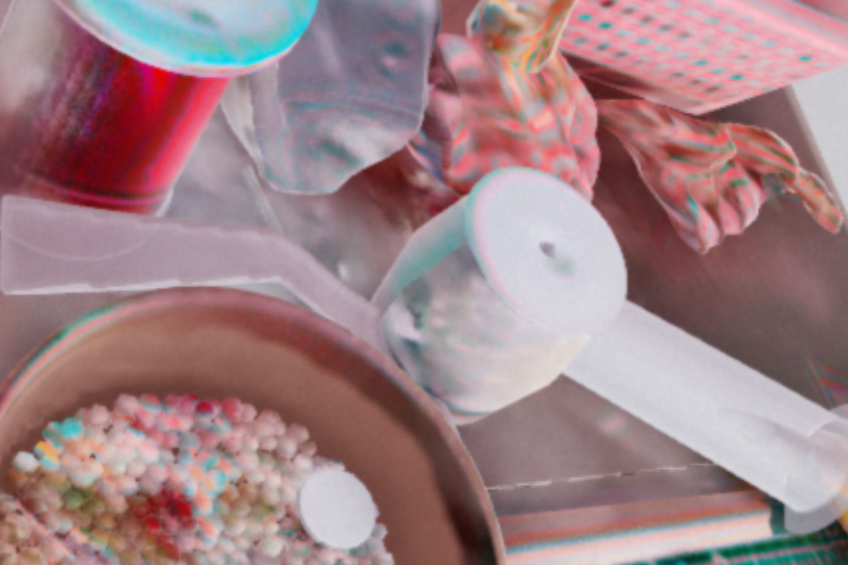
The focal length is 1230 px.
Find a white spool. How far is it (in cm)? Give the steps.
Position in the image: (514, 285)
Edge pixels: (431, 219), (569, 362)
Span in the image = sqrt((569 - 431)^2 + (362 - 219)^2) = 199 px
Physical span ≈ 6.2 cm
Depth = focal length * physical span / span in the image = 1230 * 6.2 / 199 = 38.3 cm
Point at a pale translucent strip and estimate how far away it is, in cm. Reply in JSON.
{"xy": [58, 263], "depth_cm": 33.4}
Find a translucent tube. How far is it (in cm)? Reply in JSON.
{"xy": [753, 424], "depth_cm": 44.6}
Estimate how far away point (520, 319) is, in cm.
36.5
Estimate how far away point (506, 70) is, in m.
0.439
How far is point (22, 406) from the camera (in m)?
0.313
